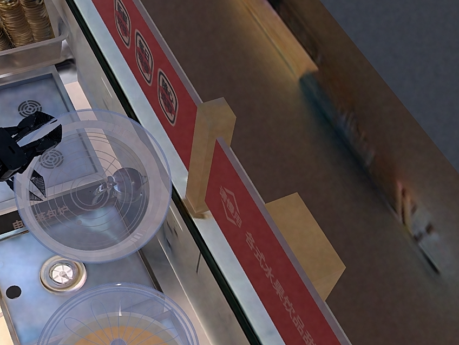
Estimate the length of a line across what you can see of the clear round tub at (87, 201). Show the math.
Real size ≈ 31.9 cm
Endpoints: (66, 259), (120, 113)
Apparent size = √((120 - 66)² + (259 - 113)²) = 156 px
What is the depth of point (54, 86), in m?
2.05
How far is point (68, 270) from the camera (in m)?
1.53
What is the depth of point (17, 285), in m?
1.50
